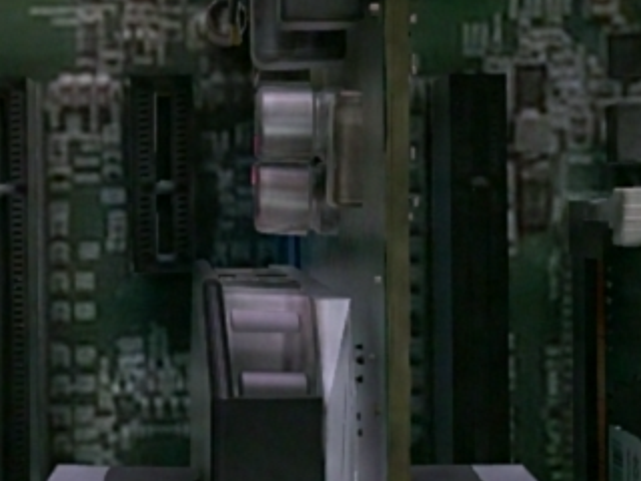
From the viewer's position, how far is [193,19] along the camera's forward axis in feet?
0.523

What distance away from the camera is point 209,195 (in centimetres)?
16.0

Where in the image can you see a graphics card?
(307, 343)

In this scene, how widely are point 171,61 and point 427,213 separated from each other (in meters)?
0.041

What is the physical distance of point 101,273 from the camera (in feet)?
0.522

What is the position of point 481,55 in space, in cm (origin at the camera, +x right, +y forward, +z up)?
(2.2, 16.4, 2.5)

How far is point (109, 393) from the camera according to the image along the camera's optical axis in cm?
16.0

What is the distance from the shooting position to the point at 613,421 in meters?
0.160

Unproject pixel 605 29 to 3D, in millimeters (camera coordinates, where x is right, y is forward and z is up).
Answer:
(39, 166, 29)

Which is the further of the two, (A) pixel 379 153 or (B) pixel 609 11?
(B) pixel 609 11

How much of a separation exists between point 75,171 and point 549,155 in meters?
0.065

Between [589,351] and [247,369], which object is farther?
[589,351]

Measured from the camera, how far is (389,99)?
0.091 metres

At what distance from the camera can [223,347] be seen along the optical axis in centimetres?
9.6

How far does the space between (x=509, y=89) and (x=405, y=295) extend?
0.080 meters

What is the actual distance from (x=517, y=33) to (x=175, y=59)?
1.85 inches

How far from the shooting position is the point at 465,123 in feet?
0.505

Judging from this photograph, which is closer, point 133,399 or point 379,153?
point 379,153
